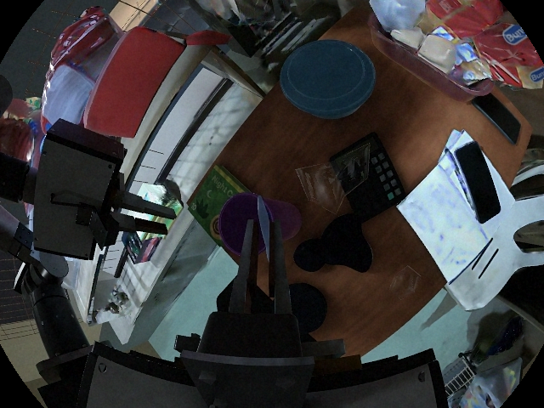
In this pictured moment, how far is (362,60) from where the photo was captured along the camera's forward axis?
310mm

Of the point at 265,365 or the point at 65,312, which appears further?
the point at 65,312

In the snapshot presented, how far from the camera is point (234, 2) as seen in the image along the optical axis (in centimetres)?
31.2

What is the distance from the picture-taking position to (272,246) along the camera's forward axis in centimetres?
11.8

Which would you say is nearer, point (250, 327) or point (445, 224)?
point (250, 327)

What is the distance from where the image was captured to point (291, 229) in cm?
35.7

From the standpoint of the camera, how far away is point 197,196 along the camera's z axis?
497 mm

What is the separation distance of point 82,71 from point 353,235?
569 millimetres

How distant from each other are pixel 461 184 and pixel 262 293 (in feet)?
2.88

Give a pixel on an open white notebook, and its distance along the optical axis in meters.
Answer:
(441, 210), 0.316 meters

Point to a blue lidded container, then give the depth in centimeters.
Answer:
(311, 73), 34.3 centimeters

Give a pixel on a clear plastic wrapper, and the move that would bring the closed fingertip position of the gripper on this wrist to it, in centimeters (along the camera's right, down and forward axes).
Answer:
(398, 286), offset (25.0, 14.3, 19.6)

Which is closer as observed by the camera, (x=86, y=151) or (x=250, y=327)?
(x=250, y=327)

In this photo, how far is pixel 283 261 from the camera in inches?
4.30

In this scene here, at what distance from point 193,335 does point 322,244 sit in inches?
13.69

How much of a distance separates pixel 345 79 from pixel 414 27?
23.1 cm

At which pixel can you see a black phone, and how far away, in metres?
[481,183], 0.272 metres

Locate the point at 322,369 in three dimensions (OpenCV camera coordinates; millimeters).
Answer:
(18, 59, 58)

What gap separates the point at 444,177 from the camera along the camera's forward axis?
0.32 metres

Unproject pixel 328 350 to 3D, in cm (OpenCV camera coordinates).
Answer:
(2.1, 5.4, 6.2)

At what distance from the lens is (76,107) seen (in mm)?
214
